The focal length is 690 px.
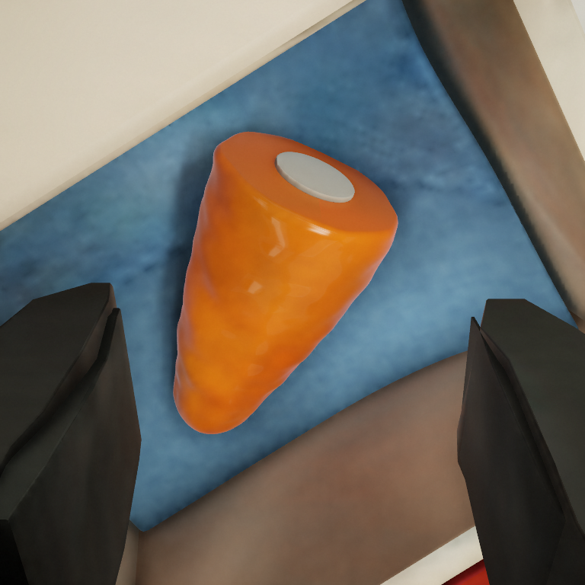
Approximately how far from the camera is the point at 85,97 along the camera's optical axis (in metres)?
0.064

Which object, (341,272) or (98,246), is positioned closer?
(341,272)

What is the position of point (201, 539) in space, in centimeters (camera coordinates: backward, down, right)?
(-13.8, 4.9, -1.8)

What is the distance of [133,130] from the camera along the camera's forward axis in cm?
6.6

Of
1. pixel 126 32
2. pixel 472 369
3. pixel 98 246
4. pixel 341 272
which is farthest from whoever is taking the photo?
pixel 98 246

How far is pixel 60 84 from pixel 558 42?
0.056 meters

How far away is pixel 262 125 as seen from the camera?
0.122 m

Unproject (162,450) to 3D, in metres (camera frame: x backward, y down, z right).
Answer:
(-0.145, 0.033, -0.027)

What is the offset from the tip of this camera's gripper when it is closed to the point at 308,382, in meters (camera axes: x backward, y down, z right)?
(-0.053, 0.007, 0.003)

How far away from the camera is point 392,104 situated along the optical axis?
0.379 ft

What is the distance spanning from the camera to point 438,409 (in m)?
0.130

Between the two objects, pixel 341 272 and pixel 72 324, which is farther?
pixel 341 272

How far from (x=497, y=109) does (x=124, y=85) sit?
61 millimetres

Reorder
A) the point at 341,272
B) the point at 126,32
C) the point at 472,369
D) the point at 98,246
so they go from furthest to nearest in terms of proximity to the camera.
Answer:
the point at 98,246, the point at 341,272, the point at 472,369, the point at 126,32

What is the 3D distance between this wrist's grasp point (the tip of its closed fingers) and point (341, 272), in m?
0.022

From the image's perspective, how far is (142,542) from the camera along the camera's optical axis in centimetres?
14.9

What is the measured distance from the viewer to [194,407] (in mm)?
130

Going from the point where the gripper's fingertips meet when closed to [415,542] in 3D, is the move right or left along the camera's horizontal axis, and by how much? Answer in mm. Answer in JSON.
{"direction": "right", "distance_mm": 18}

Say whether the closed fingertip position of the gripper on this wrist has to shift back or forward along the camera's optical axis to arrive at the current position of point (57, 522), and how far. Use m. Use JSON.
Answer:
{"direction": "back", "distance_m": 0.032}

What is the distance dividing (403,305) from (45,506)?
0.299ft

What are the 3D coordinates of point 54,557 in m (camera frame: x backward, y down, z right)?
(-0.059, 0.023, -0.020)

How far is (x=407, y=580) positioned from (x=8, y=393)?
69 mm

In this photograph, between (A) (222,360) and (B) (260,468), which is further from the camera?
(B) (260,468)

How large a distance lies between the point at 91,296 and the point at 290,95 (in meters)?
0.056

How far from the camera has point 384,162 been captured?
12.2 centimetres

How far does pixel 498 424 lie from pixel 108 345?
0.142ft

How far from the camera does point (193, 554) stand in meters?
0.136
